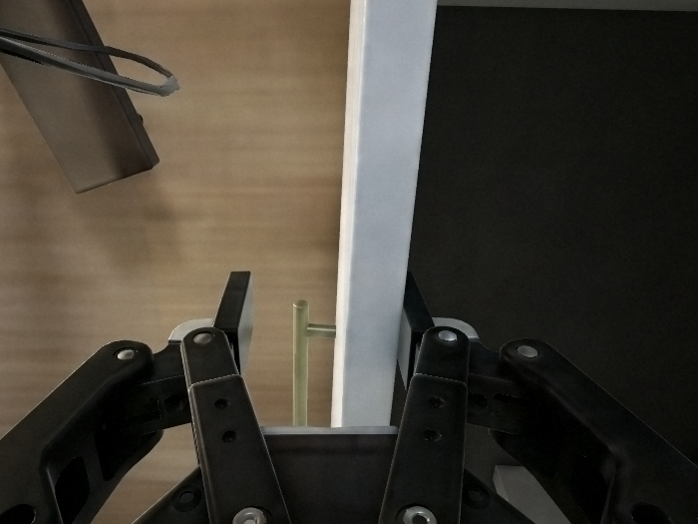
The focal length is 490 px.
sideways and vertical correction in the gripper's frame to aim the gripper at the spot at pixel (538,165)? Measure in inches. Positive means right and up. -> [6.6, -0.5]
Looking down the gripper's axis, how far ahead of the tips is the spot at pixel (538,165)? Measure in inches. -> 8.3
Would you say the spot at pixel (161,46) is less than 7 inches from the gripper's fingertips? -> no
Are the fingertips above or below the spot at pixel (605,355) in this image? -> above
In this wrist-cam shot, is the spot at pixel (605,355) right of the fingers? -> yes
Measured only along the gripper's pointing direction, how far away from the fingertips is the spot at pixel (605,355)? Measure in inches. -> 8.2
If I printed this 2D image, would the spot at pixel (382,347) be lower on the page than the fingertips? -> yes
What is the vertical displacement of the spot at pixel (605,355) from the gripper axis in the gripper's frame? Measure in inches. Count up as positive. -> -7.3
